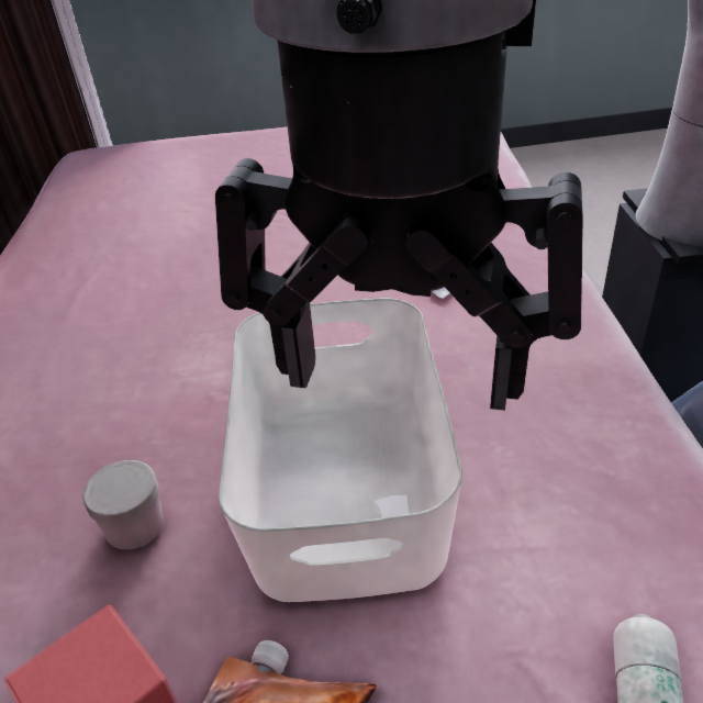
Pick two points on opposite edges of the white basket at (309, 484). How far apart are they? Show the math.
True size ≈ 16.7 cm
Opposite edges: (223, 459), (455, 440)
Size in pixels = sqrt((455 - 223)^2 + (459 - 440)^2) = 233 px
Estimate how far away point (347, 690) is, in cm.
45.1
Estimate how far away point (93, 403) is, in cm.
70.9
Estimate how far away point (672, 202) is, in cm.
83.9
